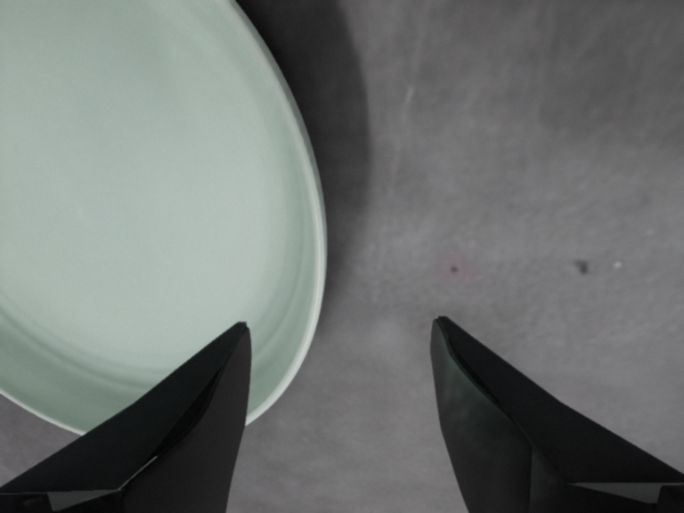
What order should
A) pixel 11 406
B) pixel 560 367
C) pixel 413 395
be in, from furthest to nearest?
1. pixel 11 406
2. pixel 413 395
3. pixel 560 367

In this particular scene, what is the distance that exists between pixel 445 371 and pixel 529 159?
81mm

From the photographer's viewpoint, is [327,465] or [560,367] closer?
[560,367]

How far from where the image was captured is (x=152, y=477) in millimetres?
75

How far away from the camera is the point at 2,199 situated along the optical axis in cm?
23.4

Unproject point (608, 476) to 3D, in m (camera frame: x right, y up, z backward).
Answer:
(0.032, -0.026, -0.072)

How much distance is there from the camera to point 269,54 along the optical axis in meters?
0.15

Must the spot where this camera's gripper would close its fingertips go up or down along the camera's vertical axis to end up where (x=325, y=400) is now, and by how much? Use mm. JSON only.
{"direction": "down", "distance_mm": 36}

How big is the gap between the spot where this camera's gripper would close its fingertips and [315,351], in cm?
9.5

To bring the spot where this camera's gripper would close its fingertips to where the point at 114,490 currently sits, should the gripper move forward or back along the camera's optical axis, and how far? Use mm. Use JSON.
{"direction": "back", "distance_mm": 58}

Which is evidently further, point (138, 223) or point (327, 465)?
point (327, 465)

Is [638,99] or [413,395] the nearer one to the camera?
[638,99]

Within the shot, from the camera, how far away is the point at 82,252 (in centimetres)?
23.2

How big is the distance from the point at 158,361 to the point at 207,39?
0.13 m

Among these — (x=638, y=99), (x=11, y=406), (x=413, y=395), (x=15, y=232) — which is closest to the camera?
(x=638, y=99)

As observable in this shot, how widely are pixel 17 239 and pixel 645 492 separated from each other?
0.24 m

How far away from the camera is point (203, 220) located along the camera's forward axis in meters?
0.21

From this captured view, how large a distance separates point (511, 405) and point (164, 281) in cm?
16.4

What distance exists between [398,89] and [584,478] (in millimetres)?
123

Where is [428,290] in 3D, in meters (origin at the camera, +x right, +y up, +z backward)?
(0.028, -0.011, -0.194)

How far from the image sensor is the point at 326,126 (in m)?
0.18

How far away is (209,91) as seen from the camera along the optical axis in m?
0.18

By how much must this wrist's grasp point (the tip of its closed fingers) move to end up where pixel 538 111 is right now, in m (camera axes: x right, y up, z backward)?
(0.052, 0.058, -0.032)

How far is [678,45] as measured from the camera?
143 mm

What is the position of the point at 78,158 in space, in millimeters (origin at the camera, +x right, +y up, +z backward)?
(-94, 35, -213)

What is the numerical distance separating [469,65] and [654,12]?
4.4cm

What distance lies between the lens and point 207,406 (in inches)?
3.53
